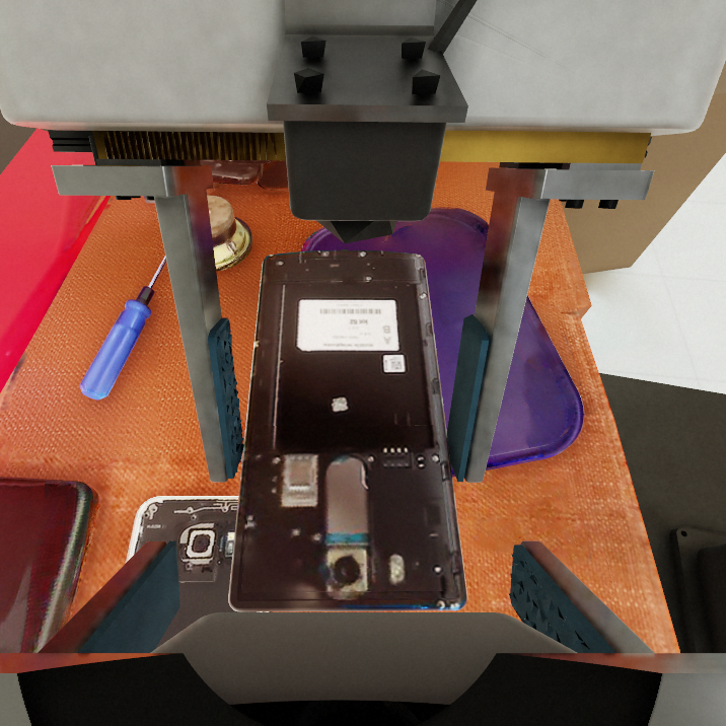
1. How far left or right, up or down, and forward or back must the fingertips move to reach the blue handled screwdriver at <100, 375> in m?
left 0.138m, then up 0.045m, then forward 0.131m
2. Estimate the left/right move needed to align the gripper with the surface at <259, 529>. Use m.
left 0.028m
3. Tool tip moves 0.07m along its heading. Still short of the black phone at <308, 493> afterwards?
no
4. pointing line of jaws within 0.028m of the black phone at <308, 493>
yes
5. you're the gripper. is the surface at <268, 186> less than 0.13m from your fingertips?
no
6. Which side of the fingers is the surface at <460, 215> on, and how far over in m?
right 0.090m
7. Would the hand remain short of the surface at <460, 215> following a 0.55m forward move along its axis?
no
